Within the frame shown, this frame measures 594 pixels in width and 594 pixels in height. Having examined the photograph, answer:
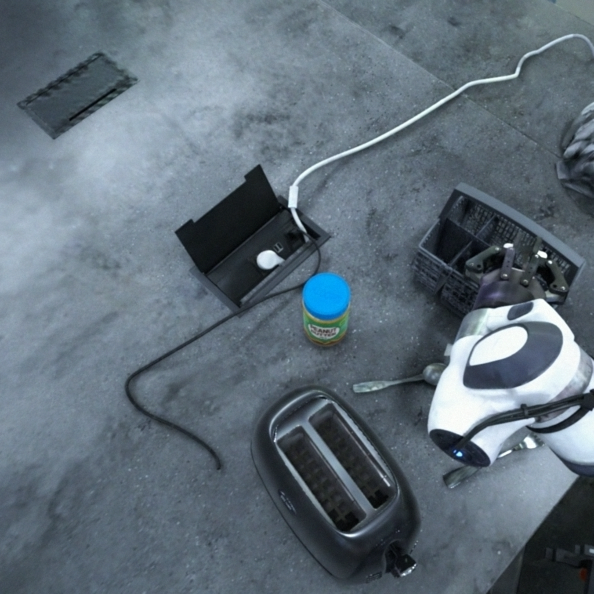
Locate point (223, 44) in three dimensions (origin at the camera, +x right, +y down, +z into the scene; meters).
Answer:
(-0.162, -0.553, 1.371)

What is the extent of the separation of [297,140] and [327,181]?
0.386 feet

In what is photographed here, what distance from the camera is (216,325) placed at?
40.40 inches

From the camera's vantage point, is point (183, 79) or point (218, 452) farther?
point (183, 79)

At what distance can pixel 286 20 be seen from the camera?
1.400 meters

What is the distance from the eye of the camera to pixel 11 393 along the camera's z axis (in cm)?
102.5

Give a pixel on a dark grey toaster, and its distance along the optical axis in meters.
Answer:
(301, 460), 0.846 meters

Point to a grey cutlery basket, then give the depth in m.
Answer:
[449, 236], 1.041 m

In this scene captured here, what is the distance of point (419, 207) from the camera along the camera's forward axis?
3.821ft

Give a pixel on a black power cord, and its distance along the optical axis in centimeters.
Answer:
(294, 232), 115.0 centimeters

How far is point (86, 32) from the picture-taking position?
1.402 meters

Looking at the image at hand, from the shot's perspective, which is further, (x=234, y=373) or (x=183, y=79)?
(x=183, y=79)

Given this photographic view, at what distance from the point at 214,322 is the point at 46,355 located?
0.287 metres

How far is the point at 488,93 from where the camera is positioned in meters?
1.291

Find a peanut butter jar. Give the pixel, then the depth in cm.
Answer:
(329, 331), 98.4 cm

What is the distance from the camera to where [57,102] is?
1.307m

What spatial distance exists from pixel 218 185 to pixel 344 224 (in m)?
0.256

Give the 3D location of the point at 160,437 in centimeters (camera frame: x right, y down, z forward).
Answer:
(-21.4, 22.2, 98.5)

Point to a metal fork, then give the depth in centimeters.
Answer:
[452,482], 93.6 centimeters

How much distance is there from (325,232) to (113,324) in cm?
40.9

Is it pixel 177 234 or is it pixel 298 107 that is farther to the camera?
pixel 298 107

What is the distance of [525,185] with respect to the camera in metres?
1.179
